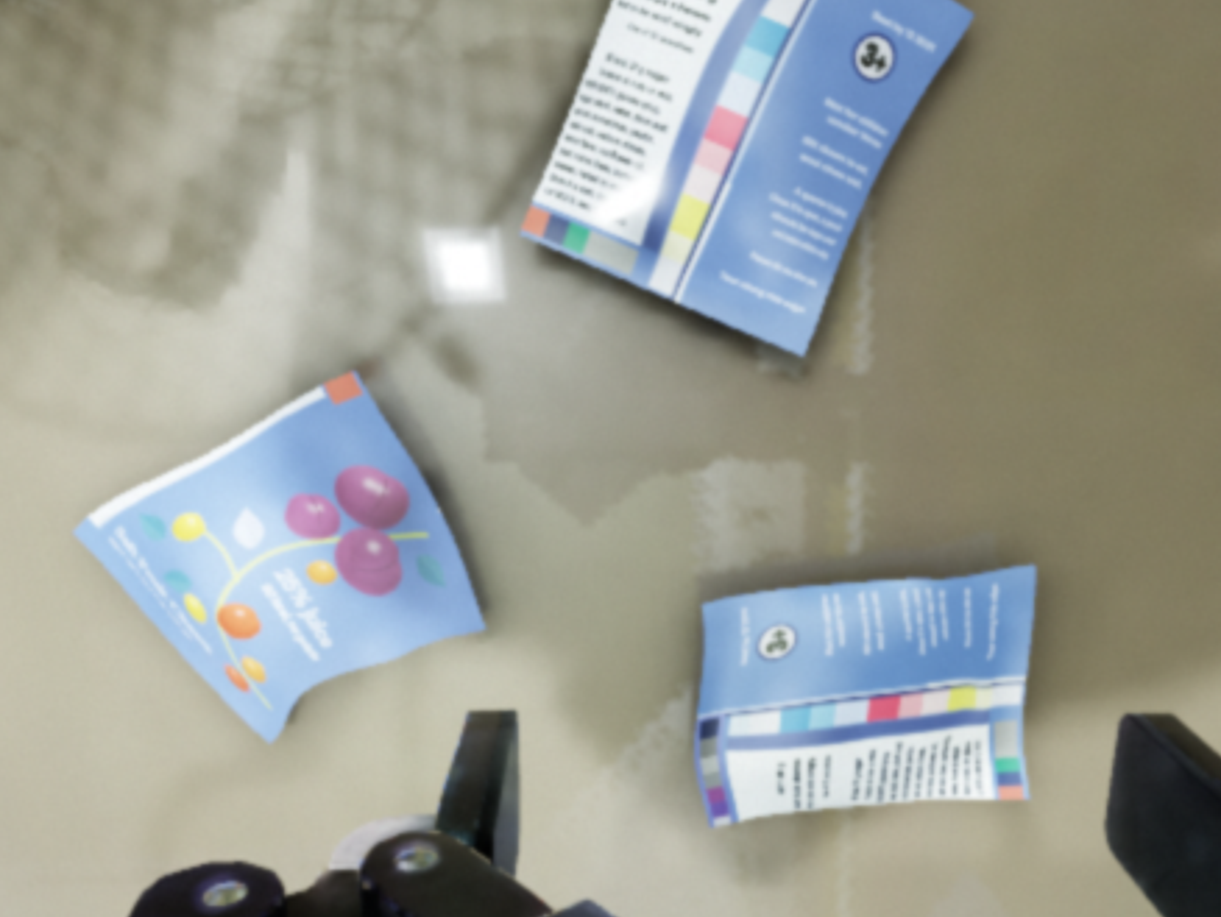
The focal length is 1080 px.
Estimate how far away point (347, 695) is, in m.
0.266
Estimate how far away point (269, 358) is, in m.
0.240
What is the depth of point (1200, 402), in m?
0.243
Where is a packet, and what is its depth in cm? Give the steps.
Position in the image: (807, 101)
Edges: (594, 49), (877, 172)
Size in the image = sqrt((877 - 594)^2 + (172 - 49)^2) = 309 px
Physical size: about 6.3 cm
Depth = focal length * physical size / size in the image = 1080 * 6.3 / 309 = 22.0 cm
